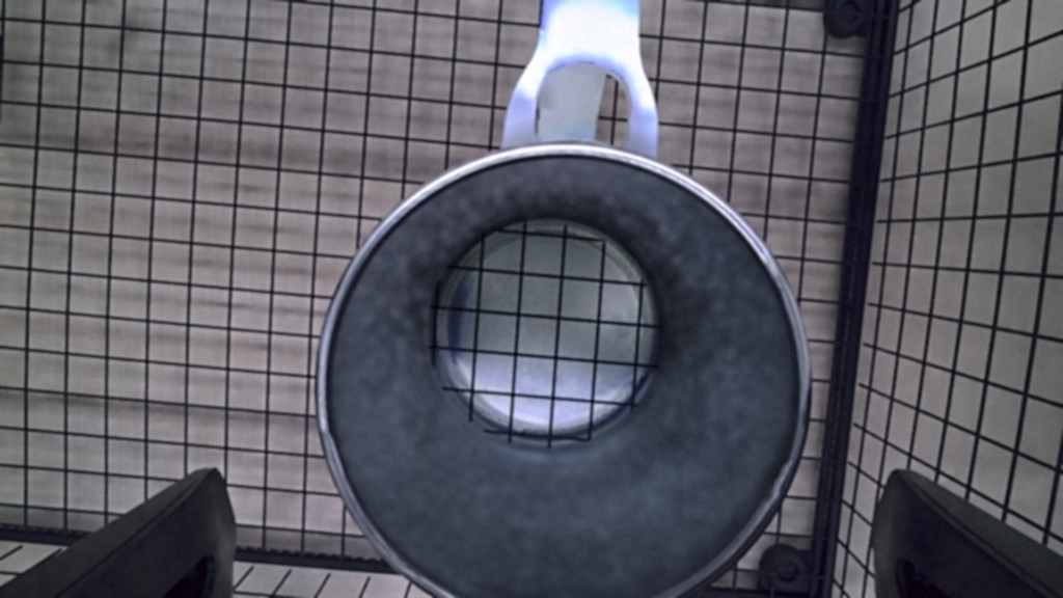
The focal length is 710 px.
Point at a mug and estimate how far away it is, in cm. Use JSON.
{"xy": [714, 345], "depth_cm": 17.4}
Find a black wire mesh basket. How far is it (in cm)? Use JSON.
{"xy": [805, 565], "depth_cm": 23.0}
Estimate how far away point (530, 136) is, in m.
0.13
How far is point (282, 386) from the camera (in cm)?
23.3
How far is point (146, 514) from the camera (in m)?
0.09
